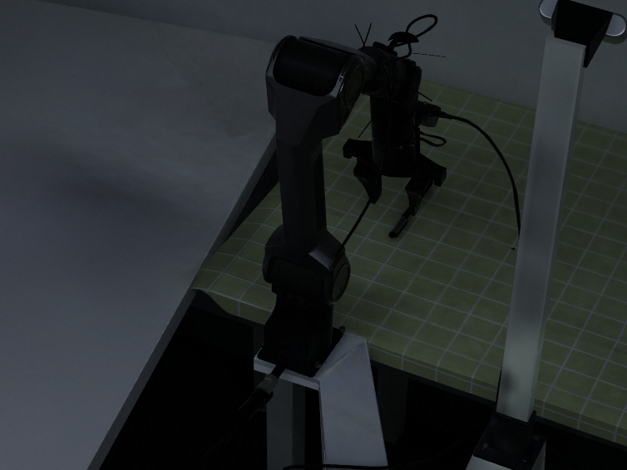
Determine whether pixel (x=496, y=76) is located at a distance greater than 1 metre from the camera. Yes
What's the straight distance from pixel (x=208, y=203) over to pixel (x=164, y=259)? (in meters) 0.14
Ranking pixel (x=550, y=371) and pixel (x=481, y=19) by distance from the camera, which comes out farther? pixel (x=481, y=19)
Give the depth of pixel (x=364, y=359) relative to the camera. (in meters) 1.97
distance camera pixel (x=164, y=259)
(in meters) 2.11
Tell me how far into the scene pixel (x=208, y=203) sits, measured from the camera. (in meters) 2.21
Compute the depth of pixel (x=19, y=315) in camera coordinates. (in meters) 2.02
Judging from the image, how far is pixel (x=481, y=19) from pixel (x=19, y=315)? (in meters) 0.84
